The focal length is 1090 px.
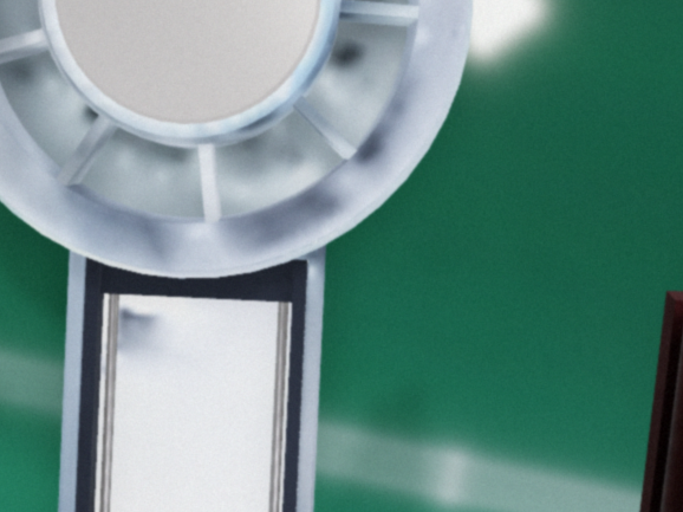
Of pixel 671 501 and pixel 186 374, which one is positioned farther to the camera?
pixel 186 374

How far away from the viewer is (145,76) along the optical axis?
103mm

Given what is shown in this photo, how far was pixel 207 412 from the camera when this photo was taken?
127 mm

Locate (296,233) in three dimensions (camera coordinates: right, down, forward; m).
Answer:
(-0.004, -0.002, 0.105)

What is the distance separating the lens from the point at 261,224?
105 mm

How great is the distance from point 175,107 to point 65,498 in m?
0.05

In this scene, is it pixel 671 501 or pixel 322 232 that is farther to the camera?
pixel 322 232

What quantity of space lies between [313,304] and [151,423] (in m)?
0.02

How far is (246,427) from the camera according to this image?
5.00 inches

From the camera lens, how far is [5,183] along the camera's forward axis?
0.10 meters

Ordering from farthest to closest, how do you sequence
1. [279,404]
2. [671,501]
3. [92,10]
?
[279,404]
[92,10]
[671,501]

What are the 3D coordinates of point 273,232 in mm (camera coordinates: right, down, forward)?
(-7, -2, 105)

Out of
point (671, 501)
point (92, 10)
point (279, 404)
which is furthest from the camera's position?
point (279, 404)

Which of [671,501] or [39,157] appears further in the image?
[39,157]

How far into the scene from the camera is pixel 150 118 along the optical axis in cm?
10.3

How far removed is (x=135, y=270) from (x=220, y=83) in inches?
0.80

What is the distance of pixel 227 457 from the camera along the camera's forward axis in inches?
5.00

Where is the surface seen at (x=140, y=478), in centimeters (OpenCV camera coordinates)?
(-2.4, 2.6, 12.7)

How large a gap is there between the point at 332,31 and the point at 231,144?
0.02 metres

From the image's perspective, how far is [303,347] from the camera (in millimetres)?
123

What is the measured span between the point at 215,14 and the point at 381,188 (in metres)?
0.02

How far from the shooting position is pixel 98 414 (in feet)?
0.41
